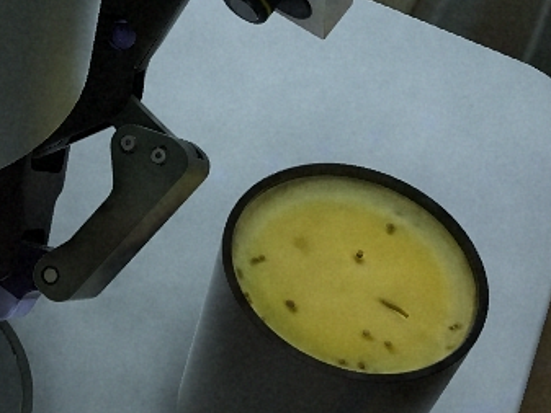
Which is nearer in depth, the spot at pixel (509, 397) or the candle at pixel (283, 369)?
The candle at pixel (283, 369).

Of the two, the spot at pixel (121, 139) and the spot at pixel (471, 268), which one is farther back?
The spot at pixel (471, 268).

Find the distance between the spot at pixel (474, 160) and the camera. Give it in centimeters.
About 62.5 centimeters.

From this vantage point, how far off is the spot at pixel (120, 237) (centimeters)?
About 37.3 centimeters.

